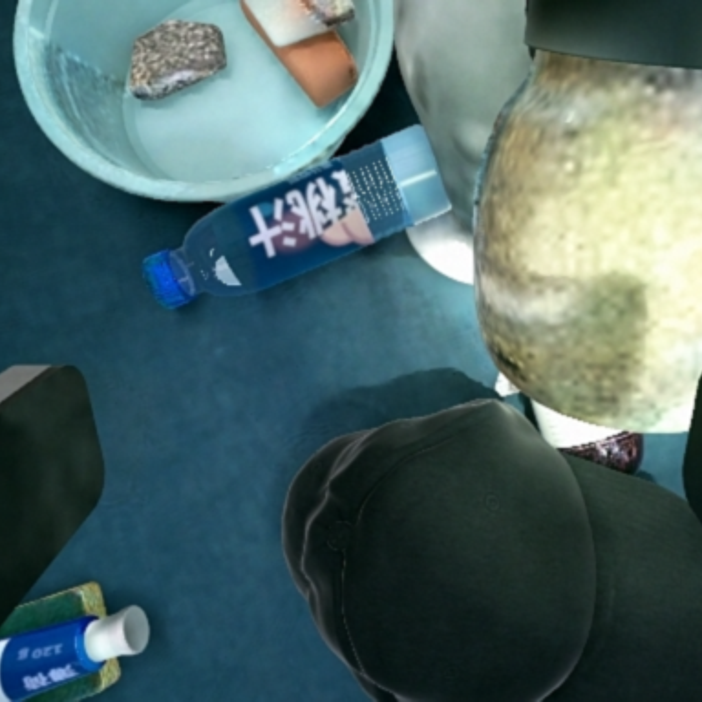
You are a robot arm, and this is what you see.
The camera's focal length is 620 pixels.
[INFO] tool-frame planar end effector move to the orange-brown block at pixel (331,63): left: 63 millimeters and up: 68 millimeters
[INFO] sideways and up-down fingertip shift to the spot at (638,158): right: 43 millimeters and up: 33 millimeters
[INFO] tool tip to the blue bottle at pixel (329,229) along axis: 342 millimeters
[INFO] finger alignment to the spot at (339,165): left: 52 millimeters and up: 0 millimeters
[INFO] left or right from the fingertips to the blue bottle at pixel (329,229): left
[INFO] end effector to the orange-brown block at pixel (331,63) axial: 429 millimeters
[INFO] L/R of the spot at (181,366) w.r.t. gripper: left
